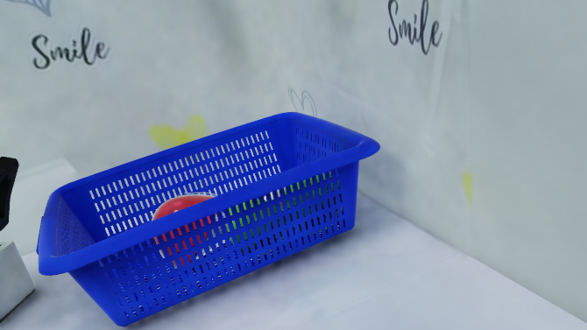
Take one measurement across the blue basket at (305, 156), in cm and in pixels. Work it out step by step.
Physical size: about 32.7 cm
Opposite edges: (48, 275), (370, 137)
Size in pixels = sqrt((370 - 48)^2 + (275 - 137)^2) = 350 px
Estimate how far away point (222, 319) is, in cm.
51.4
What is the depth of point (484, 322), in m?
0.437
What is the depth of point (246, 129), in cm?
74.0
